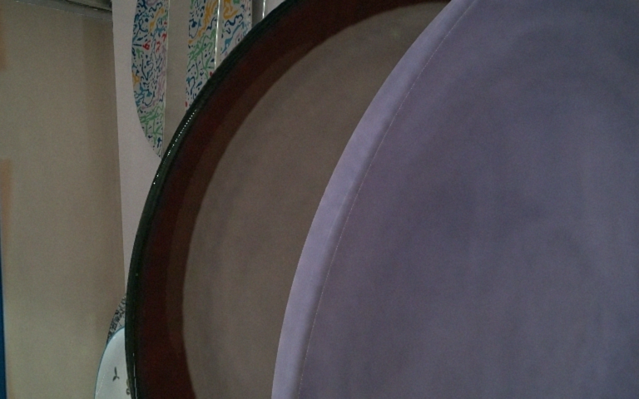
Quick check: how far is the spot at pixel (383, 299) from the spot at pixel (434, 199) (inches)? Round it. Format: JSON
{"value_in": 1}
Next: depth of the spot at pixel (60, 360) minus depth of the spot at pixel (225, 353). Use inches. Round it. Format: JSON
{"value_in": 21}
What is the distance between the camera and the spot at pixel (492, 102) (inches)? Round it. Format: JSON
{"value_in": 5}
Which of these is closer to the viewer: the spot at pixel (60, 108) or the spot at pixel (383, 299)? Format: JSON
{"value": "spot at pixel (383, 299)"}
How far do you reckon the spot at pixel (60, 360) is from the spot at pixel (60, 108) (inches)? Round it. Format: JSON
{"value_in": 13}
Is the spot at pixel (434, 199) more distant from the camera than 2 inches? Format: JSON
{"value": true}
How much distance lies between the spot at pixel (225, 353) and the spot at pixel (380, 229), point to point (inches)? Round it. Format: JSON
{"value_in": 3}
